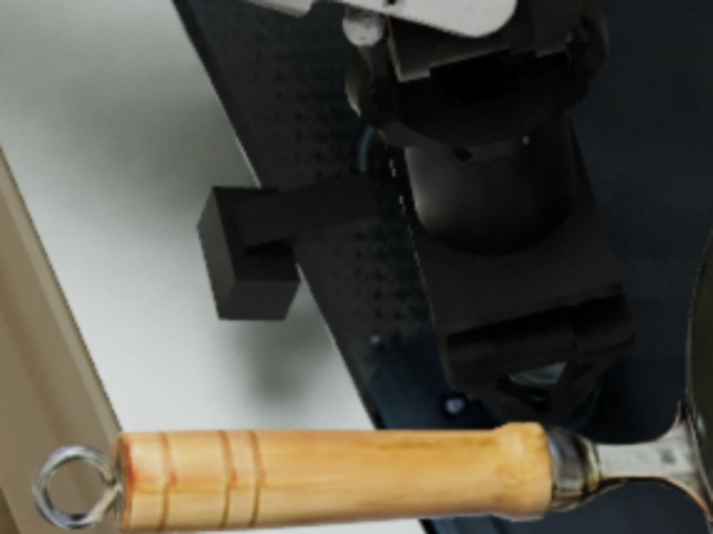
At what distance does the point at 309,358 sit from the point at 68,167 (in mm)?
124

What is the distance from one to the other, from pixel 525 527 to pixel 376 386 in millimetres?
80

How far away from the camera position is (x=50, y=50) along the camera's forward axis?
1.612 meters

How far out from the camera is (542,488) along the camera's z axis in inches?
51.80

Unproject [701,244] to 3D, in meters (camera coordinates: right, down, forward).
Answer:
(0.131, -0.008, 1.568)

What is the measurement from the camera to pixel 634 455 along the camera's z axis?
133.6 centimetres

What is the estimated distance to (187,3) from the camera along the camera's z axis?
5.309ft

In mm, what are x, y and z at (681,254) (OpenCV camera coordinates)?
(123, -5, 1565)

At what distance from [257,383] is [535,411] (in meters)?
0.116

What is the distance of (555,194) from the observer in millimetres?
1413

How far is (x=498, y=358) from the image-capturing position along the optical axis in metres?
1.425

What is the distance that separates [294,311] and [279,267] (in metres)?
0.131

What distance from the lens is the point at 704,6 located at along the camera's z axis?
5.316ft

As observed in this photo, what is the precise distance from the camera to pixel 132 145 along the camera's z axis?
159.1 cm

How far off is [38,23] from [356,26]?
332mm

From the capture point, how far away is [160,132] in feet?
5.229

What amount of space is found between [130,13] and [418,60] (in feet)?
1.027

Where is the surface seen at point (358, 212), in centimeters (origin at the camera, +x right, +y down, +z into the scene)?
(0.1, -1.9, 142.5)
